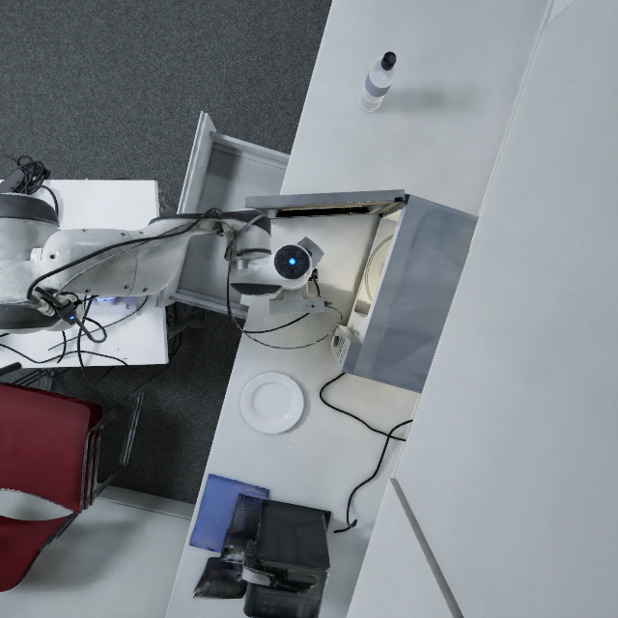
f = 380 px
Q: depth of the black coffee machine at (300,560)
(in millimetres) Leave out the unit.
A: 978
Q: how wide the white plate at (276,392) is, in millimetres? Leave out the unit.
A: 188
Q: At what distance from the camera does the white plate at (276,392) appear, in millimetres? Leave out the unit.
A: 1146
